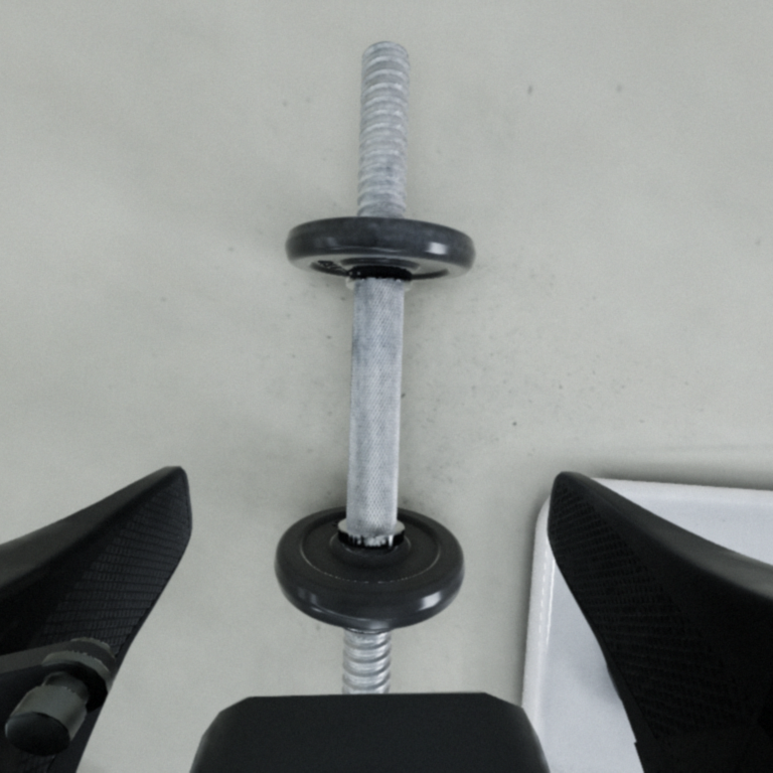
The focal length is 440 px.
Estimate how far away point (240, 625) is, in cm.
26.6
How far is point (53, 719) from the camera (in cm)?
3.6
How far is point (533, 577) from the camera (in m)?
0.259
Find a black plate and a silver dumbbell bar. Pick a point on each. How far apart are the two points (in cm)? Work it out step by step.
Black plate: pixel (436, 581), depth ≈ 18.8 cm
Silver dumbbell bar: pixel (370, 414), depth ≈ 20.9 cm
Difference across the image ≈ 7.5 cm
Depth difference = 20.9 − 18.8 = 2.1 cm
Distance = √(difference across the image² + depth difference²) = √(7.5² + 2.1²) = 7.8 cm
